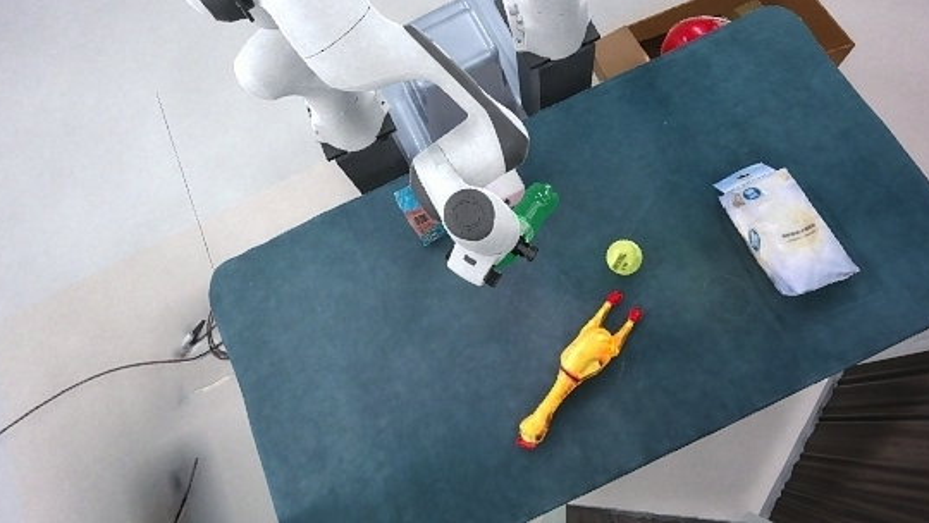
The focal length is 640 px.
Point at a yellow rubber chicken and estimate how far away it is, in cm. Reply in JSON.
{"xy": [577, 369], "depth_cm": 116.1}
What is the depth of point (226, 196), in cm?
228.6
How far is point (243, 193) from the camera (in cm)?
228.0
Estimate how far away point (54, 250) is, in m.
2.318
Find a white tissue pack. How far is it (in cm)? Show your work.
Pixel: (780, 233)
Endpoints: (739, 170), (822, 285)
Size in pixels = sqrt((822 - 739)^2 + (285 - 170)^2) = 142 px
Physical size ≈ 26.3 cm
Distance from the camera = focal length * physical size / size in pixels = 640 * 26.3 / 142 = 118.5 cm
